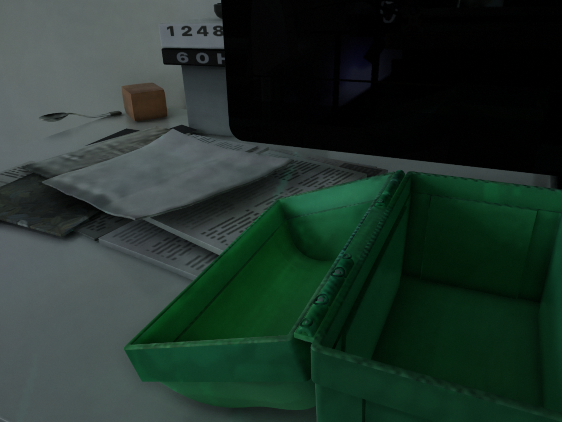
What distance separates the metal spoon at pixel (60, 115) from the camera? Use centimetres. No need to be exact. Digits only. Answer: 59
How far apart, point to point, are the rectangular box at pixel (207, 37) and the metal spoon at pixel (60, 115)? Use centimetres. No need to be exact. Digits only. Answer: 25
Estimate how far from the lens the small brown cube at pixel (139, 103) is. Use centimetres. No need to be exact. Digits only. Answer: 58
What's the z-distance of the spot at (251, 302) from the camera? Use centimetres. No need to be exact. Digits only. Answer: 23
Does the rectangular box at pixel (207, 37) appear deeper in the image than the spot at (512, 232)? Yes or no? Answer: Yes.
I need the actual distance from the small brown cube at pixel (139, 103) to the spot at (512, 232), not the on-screen one. Use centimetres. No need to be exact. Digits only. Answer: 48
Estimate the distance from the camera to the spot at (367, 51). Use centimetres. No need to be exact. Digits only. Answer: 32
